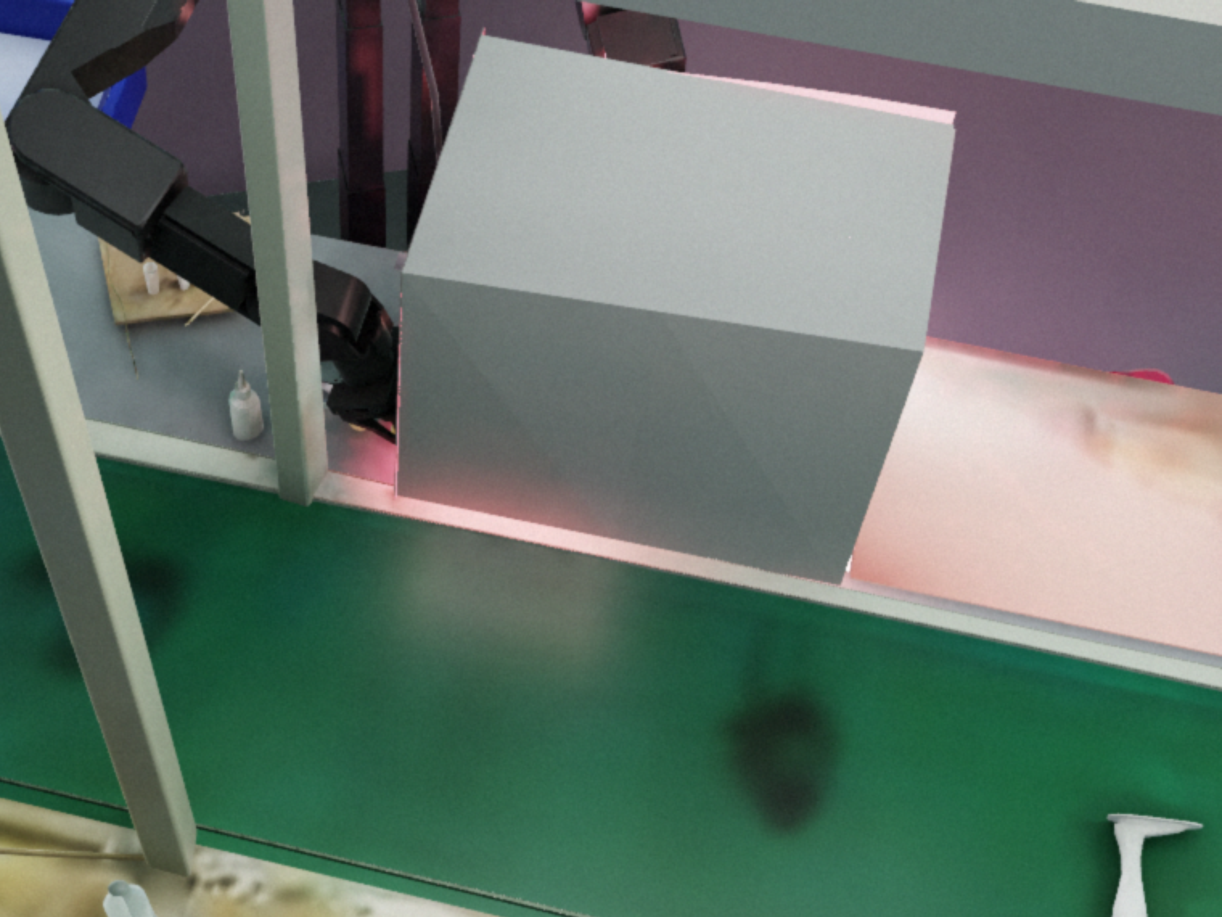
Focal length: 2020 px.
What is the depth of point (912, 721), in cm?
193.1
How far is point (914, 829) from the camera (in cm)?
187.1
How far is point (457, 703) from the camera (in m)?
1.94
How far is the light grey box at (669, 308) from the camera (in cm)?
172.0
